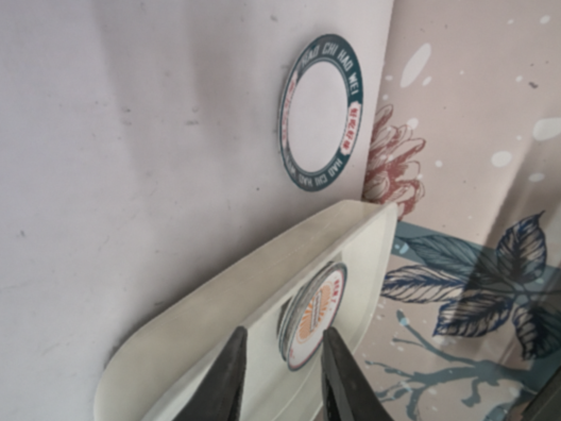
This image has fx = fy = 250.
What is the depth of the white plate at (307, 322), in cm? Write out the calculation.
Physical size: about 17.5 cm
Edges: (289, 370), (340, 267)
Apparent size = sqrt((340 - 289)^2 + (370 - 267)^2) = 115 px
Depth = focal length * physical size / apparent size = 250 * 17.5 / 115 = 38.0 cm
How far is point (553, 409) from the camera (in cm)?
38.3
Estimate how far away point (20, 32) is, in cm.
11.5
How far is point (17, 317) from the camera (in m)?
0.14
